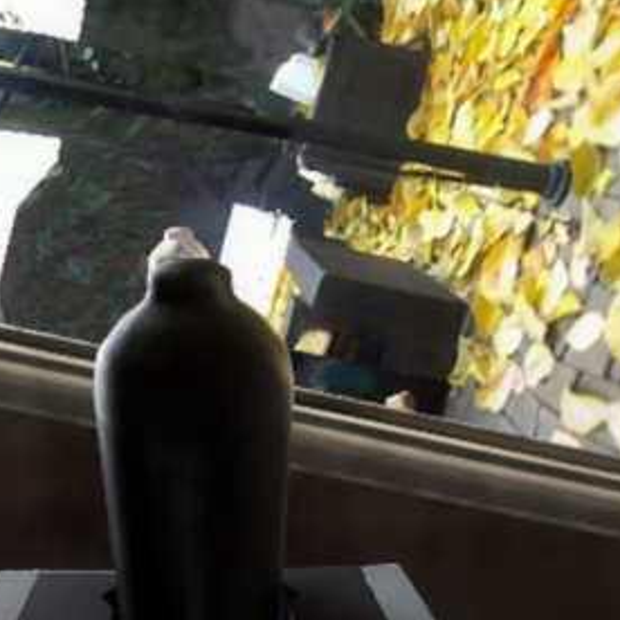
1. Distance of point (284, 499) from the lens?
Roughly 7.2 cm.
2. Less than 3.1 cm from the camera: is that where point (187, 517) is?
nope
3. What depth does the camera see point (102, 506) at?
12.9 cm, roughly.
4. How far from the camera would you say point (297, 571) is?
Looks like 8.2 cm.
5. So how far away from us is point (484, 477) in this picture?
It's about 14.8 cm away.
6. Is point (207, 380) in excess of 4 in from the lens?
nope
